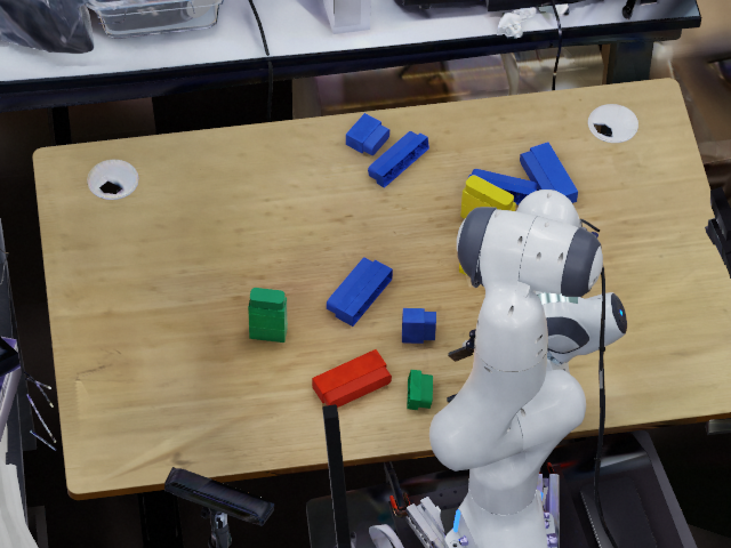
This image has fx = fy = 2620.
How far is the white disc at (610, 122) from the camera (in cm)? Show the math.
True size: about 8.9 cm
Edges: (589, 122), (637, 122)
Size in the image = 637 - 589 = 48 px
Distance = focal length * true size / size in the image = 2620 * 8.9 / 48 = 485.8 cm
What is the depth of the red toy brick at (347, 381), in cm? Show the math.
True size: about 13.2 cm
Edges: (317, 396), (386, 364)
Size in the image = sqrt((386 - 317)^2 + (396 - 364)^2) = 76 px
Distance = focal length * true size / size in the image = 2620 * 13.2 / 76 = 455.1 cm
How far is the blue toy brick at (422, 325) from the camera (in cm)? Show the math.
True size: about 5.9 cm
Edges: (402, 325), (436, 325)
Size in the image = 436 - 402 = 34 px
Distance = focal length * true size / size in the image = 2620 * 5.9 / 34 = 454.6 cm
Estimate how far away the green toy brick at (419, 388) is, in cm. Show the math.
True size: about 6.7 cm
Edges: (419, 369), (419, 407)
Size in the image = 407 - 369 = 38 px
Distance = focal length * true size / size in the image = 2620 * 6.7 / 38 = 461.9 cm
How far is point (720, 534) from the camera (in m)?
5.280
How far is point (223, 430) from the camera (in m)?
4.483
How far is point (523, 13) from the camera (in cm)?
499.4
